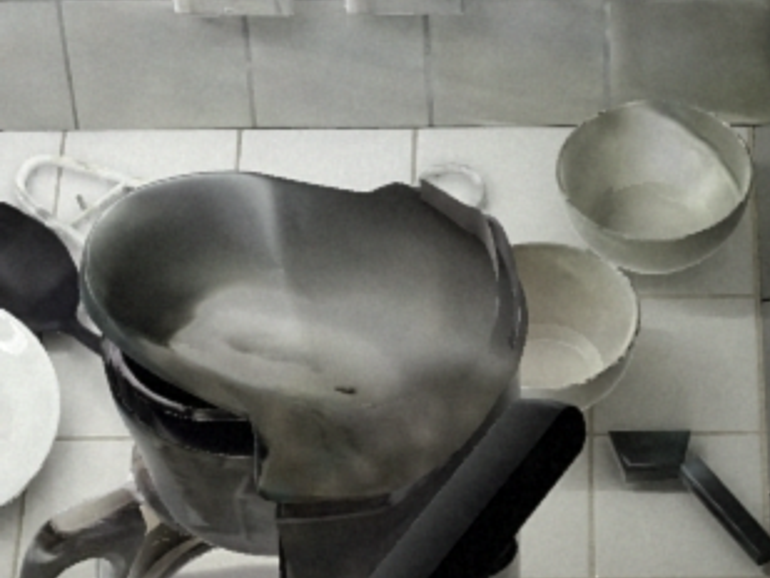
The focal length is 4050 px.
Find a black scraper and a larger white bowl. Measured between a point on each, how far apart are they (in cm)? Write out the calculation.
Black scraper: pixel (706, 487), depth: about 237.2 cm
Larger white bowl: pixel (666, 195), depth: about 254.2 cm
Difference in the image plane: about 18.0 cm
Depth difference = 254.2 - 237.2 = 17.0 cm
Distance = sqrt(difference in the image plane^2 + depth difference^2) = sqrt(18.0^2 + 17.0^2) = 24.8 cm
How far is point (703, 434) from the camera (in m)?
2.42
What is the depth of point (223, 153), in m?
2.56
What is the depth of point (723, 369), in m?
2.45
